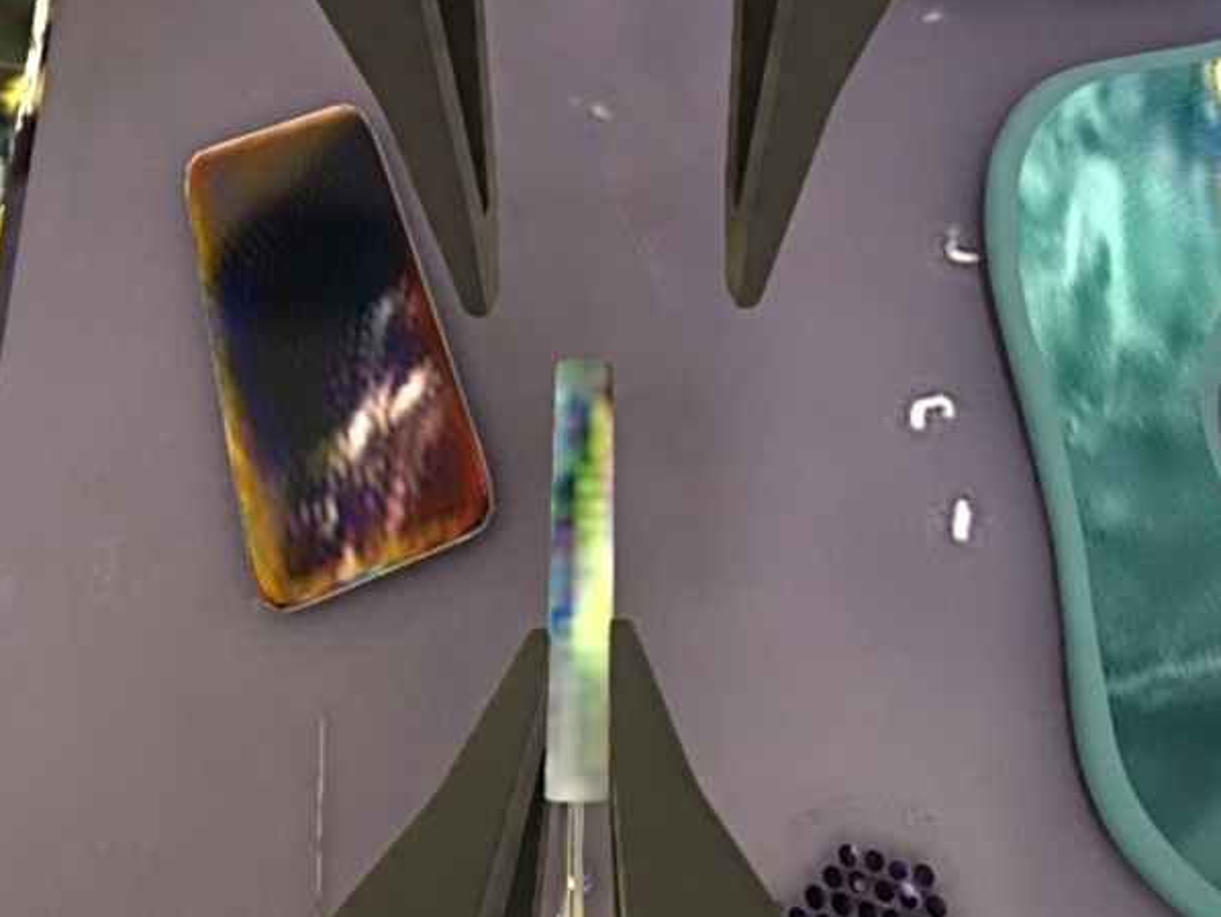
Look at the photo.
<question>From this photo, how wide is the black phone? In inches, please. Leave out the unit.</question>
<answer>2.8</answer>
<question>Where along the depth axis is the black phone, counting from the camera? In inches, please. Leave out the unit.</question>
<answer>8.5</answer>
